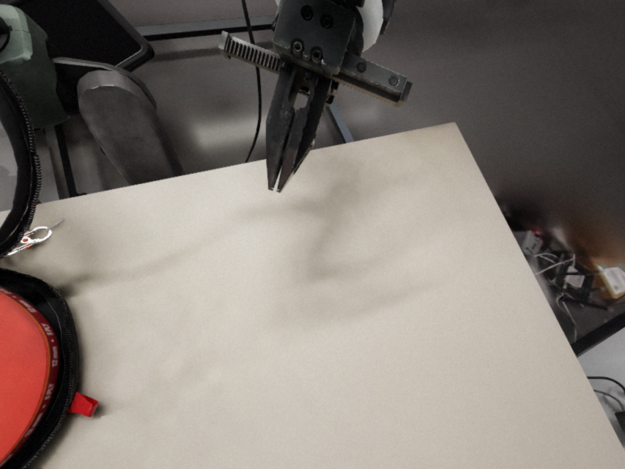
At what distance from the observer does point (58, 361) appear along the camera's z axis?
0.204m

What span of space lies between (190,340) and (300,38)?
0.239 meters

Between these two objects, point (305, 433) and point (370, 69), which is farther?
point (305, 433)

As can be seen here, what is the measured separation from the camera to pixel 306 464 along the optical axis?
21.0cm

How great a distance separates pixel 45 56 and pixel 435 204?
0.538 meters

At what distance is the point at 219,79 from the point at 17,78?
105.8 cm

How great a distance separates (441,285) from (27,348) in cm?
35.1

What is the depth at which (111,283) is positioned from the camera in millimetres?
236

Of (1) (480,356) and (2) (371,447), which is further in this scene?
(1) (480,356)

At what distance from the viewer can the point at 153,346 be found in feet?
0.738

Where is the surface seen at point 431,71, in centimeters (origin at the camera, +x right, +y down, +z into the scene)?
(73.1, -98.2, 142.8)

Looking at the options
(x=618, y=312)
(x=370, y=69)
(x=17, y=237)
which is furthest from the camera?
(x=618, y=312)

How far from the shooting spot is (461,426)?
227 mm

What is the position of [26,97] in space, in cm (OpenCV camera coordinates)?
(-36.8, -17.9, 36.2)

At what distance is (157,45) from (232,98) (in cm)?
43.3

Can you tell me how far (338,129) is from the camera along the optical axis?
109.5 centimetres

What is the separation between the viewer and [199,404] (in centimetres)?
21.6

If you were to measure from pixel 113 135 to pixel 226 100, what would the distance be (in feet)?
3.095

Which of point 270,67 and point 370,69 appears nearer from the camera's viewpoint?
point 370,69

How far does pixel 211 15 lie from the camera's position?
4.413ft

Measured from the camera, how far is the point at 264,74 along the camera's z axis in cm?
128.2

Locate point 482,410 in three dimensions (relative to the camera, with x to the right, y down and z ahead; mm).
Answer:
(172, 177, 233)

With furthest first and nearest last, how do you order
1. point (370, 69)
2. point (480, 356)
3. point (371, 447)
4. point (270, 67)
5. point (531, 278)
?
1. point (531, 278)
2. point (480, 356)
3. point (371, 447)
4. point (270, 67)
5. point (370, 69)
